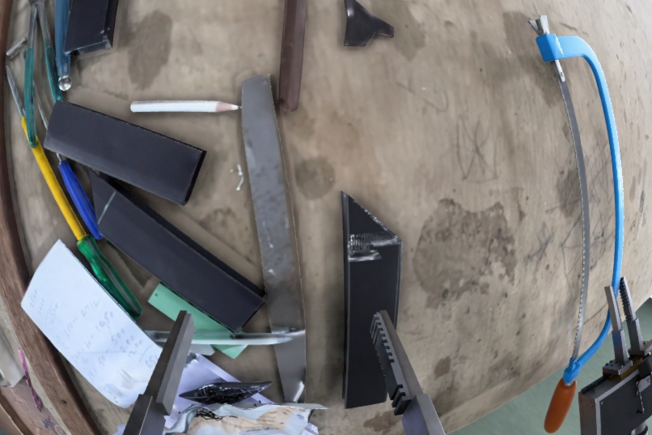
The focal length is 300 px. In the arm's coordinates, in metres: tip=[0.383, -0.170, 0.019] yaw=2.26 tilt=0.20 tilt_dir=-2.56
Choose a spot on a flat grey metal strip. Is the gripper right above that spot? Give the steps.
Flat grey metal strip: pixel (276, 186)
Spot straight below the gripper: (280, 270)
Error right in the picture ≈ -0.003 m
Error up in the picture ≈ 0.059 m
Picture right, in the arm's axes = (cos(yaw), sin(yaw)) = (cos(2.26), sin(2.26)) = (-0.636, 0.772)
Picture up, in the arm's axes = (-sin(yaw), cos(yaw)) = (-0.772, -0.636)
Move = error right × picture right + error up × picture up = -0.003 × (-0.636, 0.772) + 0.059 × (-0.772, -0.636) = (-0.044, -0.040) m
Target = tip + move = (0.383, -0.170) + (-0.044, -0.040) = (0.339, -0.210) m
Length of the move = √((-0.044)² + (-0.040)²) = 0.059 m
Lined up (within 0.02 m)? 0.059 ≥ 0.02, so no
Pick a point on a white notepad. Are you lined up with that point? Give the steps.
White notepad: pixel (81, 333)
Spot straight below the gripper: (280, 270)
Error right in the picture ≈ -0.172 m
Error up in the picture ≈ -0.056 m
Picture right, in the arm's axes = (cos(yaw), sin(yaw)) = (cos(2.26), sin(2.26)) = (-0.636, 0.772)
Picture up, in the arm's axes = (-sin(yaw), cos(yaw)) = (-0.772, -0.636)
Move = error right × picture right + error up × picture up = -0.172 × (-0.636, 0.772) + (-0.056) × (-0.772, -0.636) = (0.153, -0.097) m
Target = tip + move = (0.383, -0.170) + (0.153, -0.097) = (0.536, -0.267) m
Length of the move = √(0.153² + (-0.097)²) = 0.181 m
Lined up (within 0.02 m)? 0.181 ≥ 0.02, so no
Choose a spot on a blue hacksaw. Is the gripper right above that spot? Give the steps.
Blue hacksaw: pixel (560, 45)
Spot straight below the gripper: (280, 270)
Error right in the picture ≈ 0.222 m
Error up in the picture ≈ 0.191 m
Picture right, in the arm's axes = (cos(yaw), sin(yaw)) = (cos(2.26), sin(2.26)) = (-0.636, 0.772)
Picture up, in the arm's axes = (-sin(yaw), cos(yaw)) = (-0.772, -0.636)
Move = error right × picture right + error up × picture up = 0.222 × (-0.636, 0.772) + 0.191 × (-0.772, -0.636) = (-0.289, 0.050) m
Target = tip + move = (0.383, -0.170) + (-0.289, 0.050) = (0.094, -0.120) m
Length of the move = √((-0.289)² + 0.050²) = 0.293 m
Lined up (within 0.02 m)? 0.293 ≥ 0.02, so no
